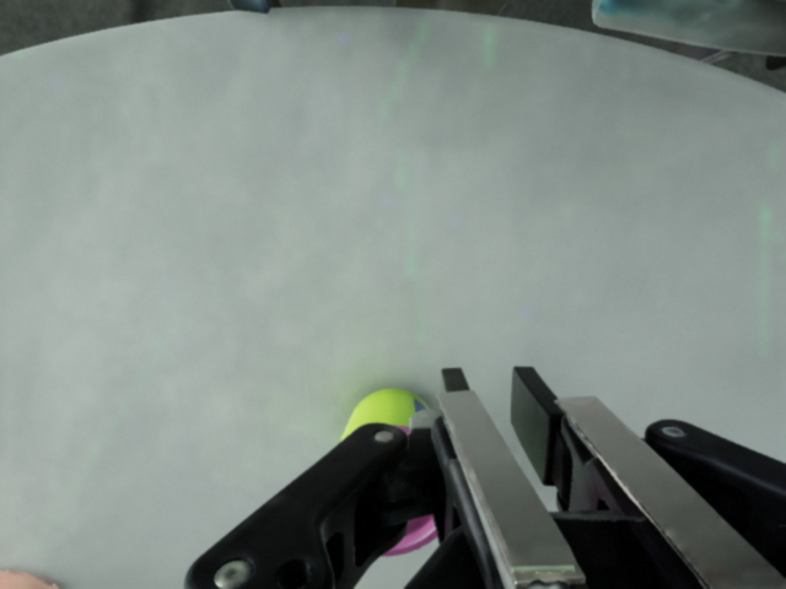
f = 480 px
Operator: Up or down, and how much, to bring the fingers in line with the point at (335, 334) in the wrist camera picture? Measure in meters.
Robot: 0.007 up
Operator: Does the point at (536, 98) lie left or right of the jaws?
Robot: right
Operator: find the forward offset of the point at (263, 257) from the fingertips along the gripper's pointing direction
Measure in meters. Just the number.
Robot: 0.047
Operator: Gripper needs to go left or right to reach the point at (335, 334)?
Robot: left
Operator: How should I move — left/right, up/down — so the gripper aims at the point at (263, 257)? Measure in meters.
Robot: 0.086 to the left and 0.041 up
